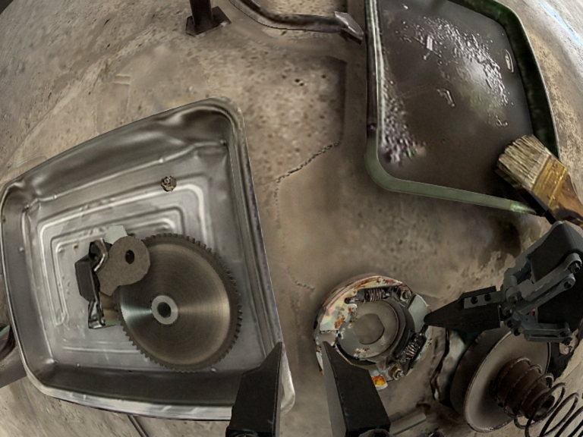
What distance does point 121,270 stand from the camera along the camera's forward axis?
7.50 inches

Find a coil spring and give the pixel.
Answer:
(496, 402)

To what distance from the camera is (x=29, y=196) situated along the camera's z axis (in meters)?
0.206

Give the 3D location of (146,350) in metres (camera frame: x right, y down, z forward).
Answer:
(-0.132, 0.121, 0.199)

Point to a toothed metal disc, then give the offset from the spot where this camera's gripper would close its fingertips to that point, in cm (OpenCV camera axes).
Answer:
[196, 278], offset (-8.0, -1.0, 8.7)

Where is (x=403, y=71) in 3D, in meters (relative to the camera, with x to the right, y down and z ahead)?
(0.107, -0.140, 0.214)

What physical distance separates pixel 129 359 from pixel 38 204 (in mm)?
212

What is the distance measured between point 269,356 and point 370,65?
0.210 meters

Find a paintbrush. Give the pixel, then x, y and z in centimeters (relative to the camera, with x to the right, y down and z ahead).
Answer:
(555,193), at (24.2, -2.3, 16.0)

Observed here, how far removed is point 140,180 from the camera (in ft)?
0.714

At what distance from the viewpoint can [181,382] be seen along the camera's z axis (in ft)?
0.653

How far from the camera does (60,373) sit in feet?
0.637

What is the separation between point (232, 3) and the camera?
0.179 meters

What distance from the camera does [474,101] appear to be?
0.694 feet

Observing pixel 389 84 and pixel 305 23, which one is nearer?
pixel 305 23

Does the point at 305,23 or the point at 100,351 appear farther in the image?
the point at 100,351

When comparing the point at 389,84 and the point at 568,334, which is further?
the point at 389,84

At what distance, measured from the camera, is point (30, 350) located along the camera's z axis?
0.178 meters

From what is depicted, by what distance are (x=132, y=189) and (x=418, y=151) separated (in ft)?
0.849

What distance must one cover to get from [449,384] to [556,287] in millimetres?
163
